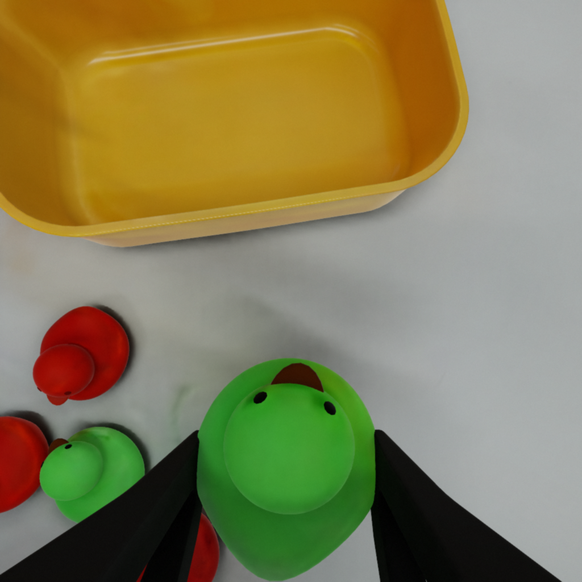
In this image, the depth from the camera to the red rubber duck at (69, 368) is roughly 20 cm.
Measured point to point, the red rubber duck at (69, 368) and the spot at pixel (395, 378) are 18 cm apart.
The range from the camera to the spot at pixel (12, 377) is 24 cm.
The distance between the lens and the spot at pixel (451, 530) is 6 cm.
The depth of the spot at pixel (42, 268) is 25 cm.
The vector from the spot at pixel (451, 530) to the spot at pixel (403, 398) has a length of 19 cm.
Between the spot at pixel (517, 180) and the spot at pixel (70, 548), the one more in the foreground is the spot at pixel (70, 548).
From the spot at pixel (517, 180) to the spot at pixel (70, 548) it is 30 cm.
